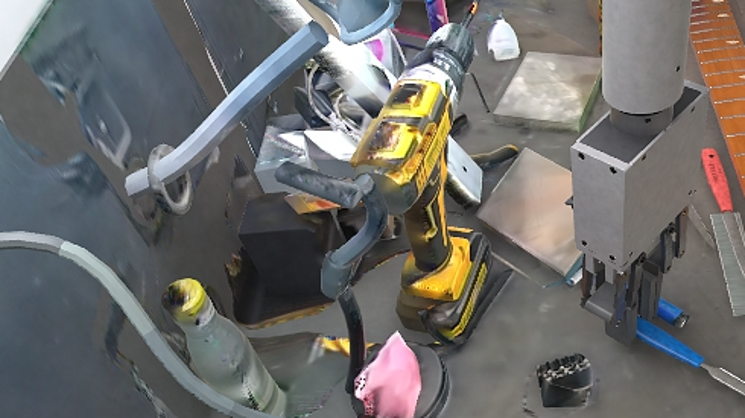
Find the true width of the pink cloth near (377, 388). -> 0.051 metres
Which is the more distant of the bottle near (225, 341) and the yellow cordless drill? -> the yellow cordless drill
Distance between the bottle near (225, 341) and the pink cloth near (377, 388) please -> 0.125 metres
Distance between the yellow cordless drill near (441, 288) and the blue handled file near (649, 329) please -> 0.178 metres
